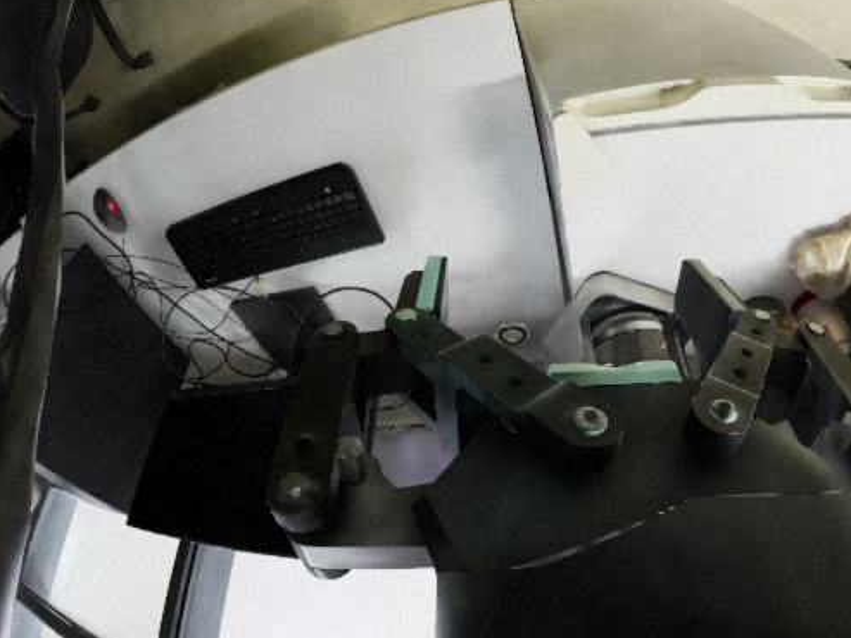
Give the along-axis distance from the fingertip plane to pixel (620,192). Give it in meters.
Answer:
0.385 m.
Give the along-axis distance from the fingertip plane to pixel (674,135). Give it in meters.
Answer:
0.359 m.
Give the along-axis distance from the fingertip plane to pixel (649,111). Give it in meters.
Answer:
0.354 m.
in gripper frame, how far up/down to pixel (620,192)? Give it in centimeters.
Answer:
Move the gripper 8.1 cm down.
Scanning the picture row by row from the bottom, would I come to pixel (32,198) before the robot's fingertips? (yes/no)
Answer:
No.
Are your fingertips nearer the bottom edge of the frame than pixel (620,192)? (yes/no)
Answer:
Yes.
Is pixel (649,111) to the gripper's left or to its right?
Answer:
Right.
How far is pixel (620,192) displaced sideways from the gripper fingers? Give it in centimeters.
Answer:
That's 14.7 cm to the right.
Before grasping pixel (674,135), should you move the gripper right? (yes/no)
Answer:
Yes.
